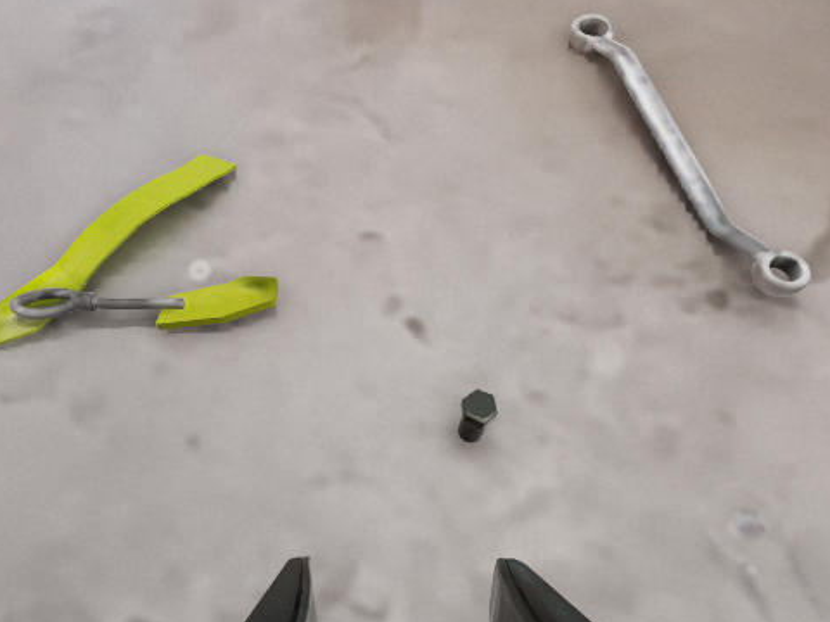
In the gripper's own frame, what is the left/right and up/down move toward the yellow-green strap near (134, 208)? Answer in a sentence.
The alignment correction needed for the yellow-green strap near (134, 208) in the tool frame is 94 mm left and 30 mm up.
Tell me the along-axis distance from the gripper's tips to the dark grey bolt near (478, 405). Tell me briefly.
95 mm.
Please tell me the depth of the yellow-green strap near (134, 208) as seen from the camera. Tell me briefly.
Roughly 239 mm.
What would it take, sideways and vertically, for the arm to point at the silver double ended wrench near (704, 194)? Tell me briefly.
Just 136 mm right and 35 mm up.
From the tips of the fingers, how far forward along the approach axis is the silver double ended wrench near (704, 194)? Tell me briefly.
Approximately 178 mm.
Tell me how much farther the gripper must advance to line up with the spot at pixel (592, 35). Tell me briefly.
The spot at pixel (592, 35): 267 mm.
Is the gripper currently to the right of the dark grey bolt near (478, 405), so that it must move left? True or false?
False.
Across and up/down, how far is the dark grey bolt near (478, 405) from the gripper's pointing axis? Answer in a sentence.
The gripper should go 33 mm right and 17 mm down.
